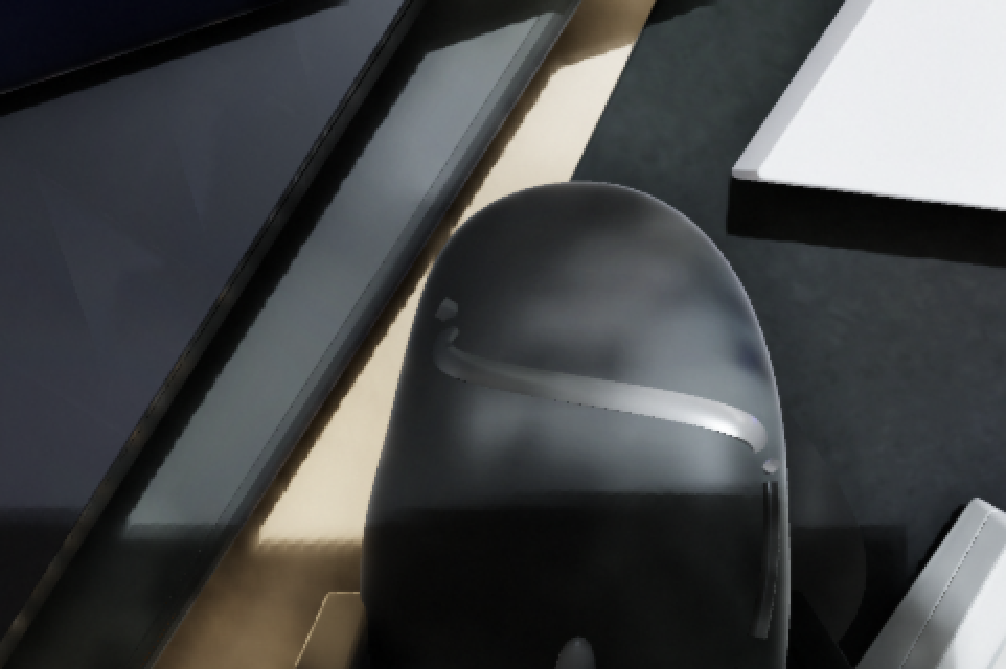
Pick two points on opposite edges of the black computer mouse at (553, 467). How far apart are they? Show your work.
Physical size ≈ 7.1 cm
Opposite edges: (376, 467), (828, 467)
Size in pixels = 828 − 376 = 452 px
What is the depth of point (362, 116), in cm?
14.7
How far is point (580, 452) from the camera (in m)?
0.133
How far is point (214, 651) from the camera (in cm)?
17.9
